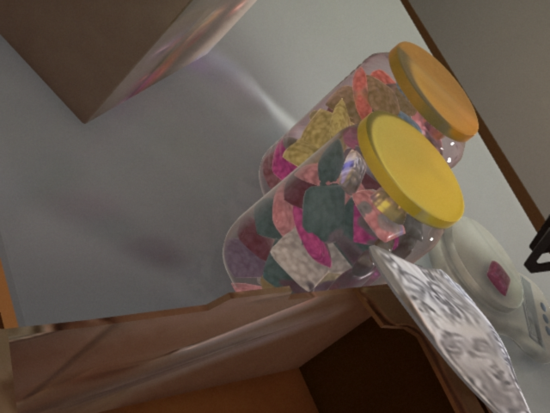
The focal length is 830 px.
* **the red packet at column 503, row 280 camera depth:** 1018 mm
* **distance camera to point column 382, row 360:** 674 mm
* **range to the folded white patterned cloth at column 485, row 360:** 598 mm
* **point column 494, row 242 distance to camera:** 1100 mm
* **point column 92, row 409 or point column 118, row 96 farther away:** point column 118, row 96
